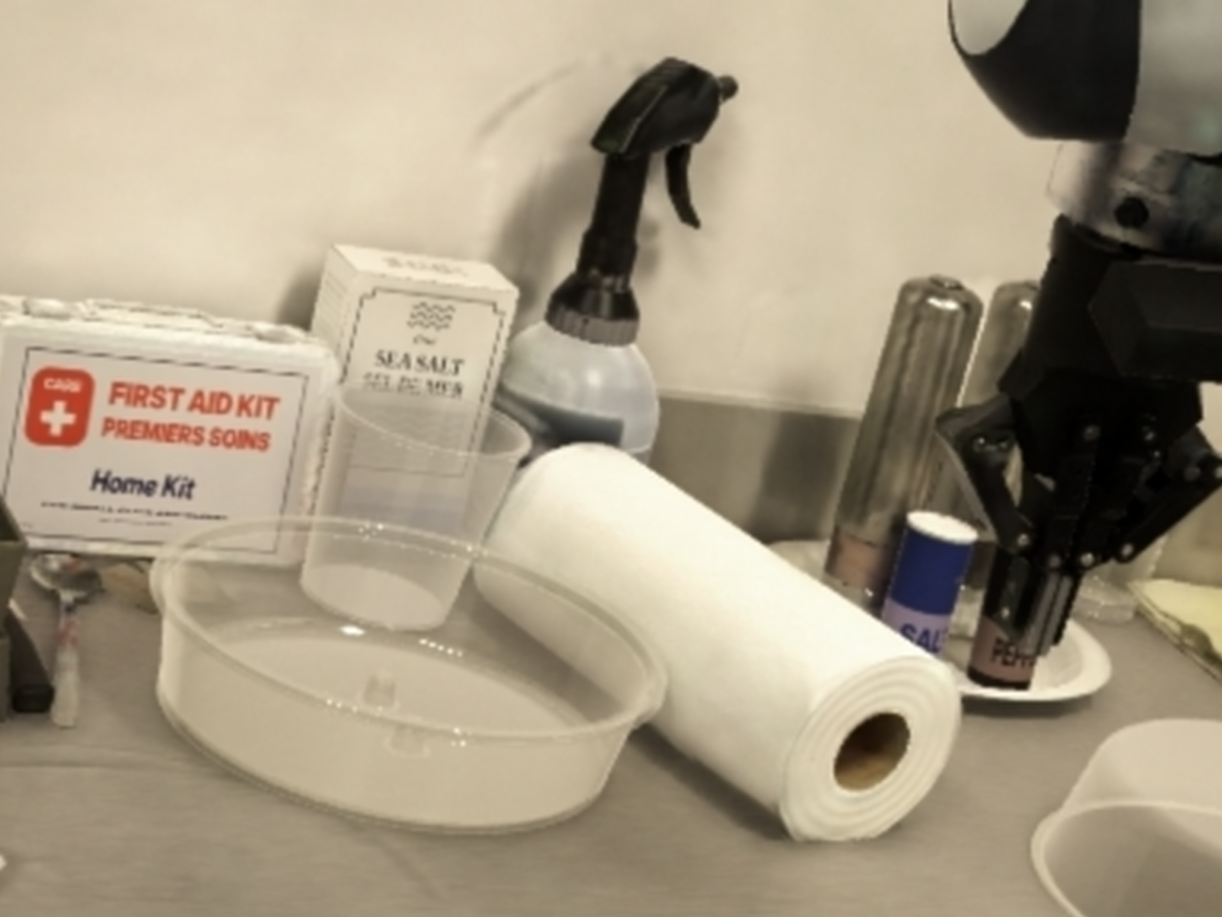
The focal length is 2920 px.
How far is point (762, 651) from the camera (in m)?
1.443
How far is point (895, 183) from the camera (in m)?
1.794
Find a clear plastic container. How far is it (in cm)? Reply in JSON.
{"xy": [405, 670], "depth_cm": 152.1}
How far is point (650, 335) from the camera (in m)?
1.772
